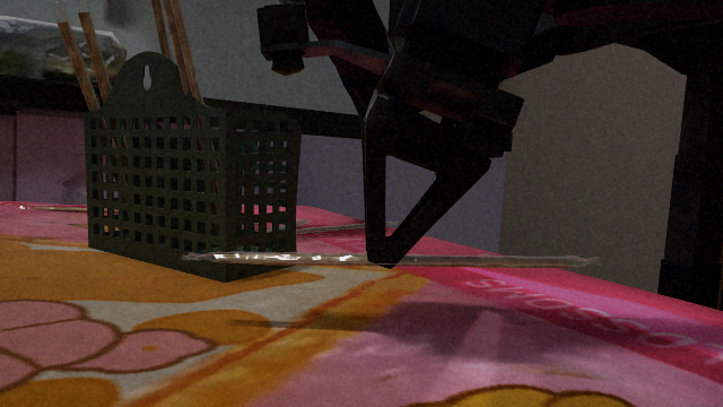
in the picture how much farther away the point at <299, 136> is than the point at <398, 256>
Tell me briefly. Roughly 15.2 centimetres.
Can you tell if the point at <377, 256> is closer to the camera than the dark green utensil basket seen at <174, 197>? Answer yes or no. Yes.
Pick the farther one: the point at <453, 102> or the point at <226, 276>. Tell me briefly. The point at <226, 276>, by depth.
